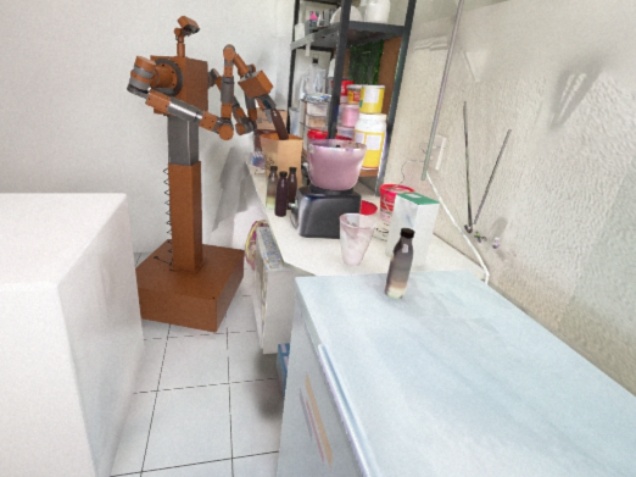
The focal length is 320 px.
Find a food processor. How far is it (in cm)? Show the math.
Location: (317, 208)
Edge pixels: (321, 237), (326, 189)
Apparent span = √((326 - 321)² + (237 - 189)²) = 48 px
Actual span ≈ 16.7 cm
Distance from the camera = focal length × actual span / apparent span = 320 × 16.7 / 48 = 111.3 cm
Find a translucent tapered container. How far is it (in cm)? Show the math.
Location: (358, 244)
Edge pixels: (358, 213), (358, 264)
Apparent span = 264 - 213 = 51 px
Actual span ≈ 15.1 cm
Distance from the camera = focal length × actual span / apparent span = 320 × 15.1 / 51 = 94.7 cm
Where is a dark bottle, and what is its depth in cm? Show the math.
Location: (280, 197)
Edge pixels: (280, 216), (283, 177)
Apparent span = √((283 - 280)² + (216 - 177)²) = 39 px
Actual span ≈ 15.9 cm
Distance from the camera = focal length × actual span / apparent span = 320 × 15.9 / 39 = 130.5 cm
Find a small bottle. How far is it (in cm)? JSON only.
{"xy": [395, 281], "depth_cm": 77.5}
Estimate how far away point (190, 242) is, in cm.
181.5
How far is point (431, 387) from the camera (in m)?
0.564
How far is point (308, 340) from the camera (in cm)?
73.7
